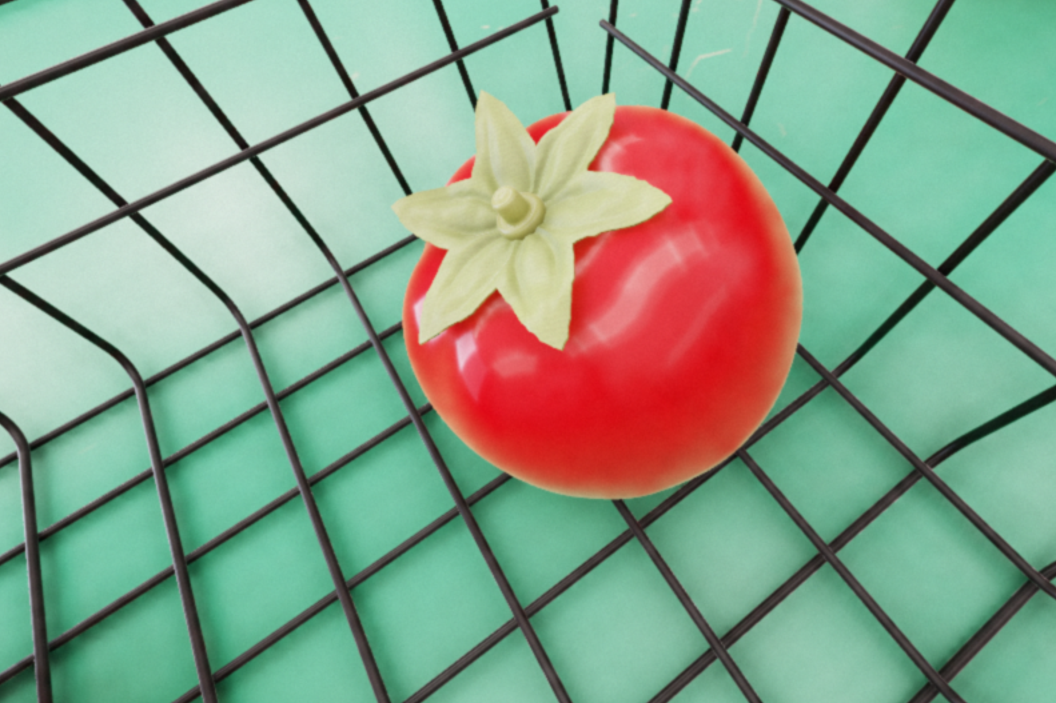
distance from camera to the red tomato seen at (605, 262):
3 in
